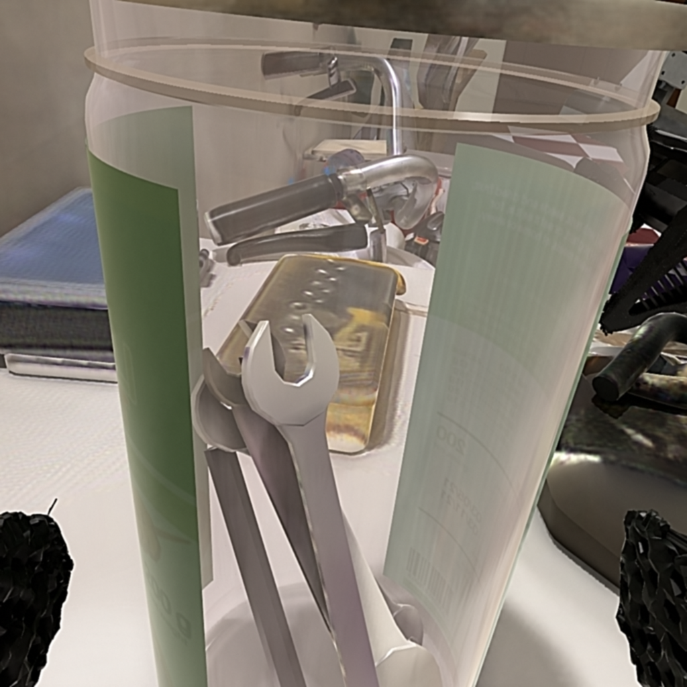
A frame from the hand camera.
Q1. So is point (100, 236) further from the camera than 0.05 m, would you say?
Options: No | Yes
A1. Yes

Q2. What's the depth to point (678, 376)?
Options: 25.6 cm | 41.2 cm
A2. 25.6 cm

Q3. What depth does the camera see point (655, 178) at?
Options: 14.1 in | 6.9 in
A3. 14.1 in

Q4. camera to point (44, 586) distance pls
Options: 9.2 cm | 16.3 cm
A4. 9.2 cm

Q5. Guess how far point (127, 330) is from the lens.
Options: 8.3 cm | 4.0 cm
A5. 8.3 cm

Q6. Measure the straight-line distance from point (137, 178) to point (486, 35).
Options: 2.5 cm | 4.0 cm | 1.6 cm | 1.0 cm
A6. 4.0 cm

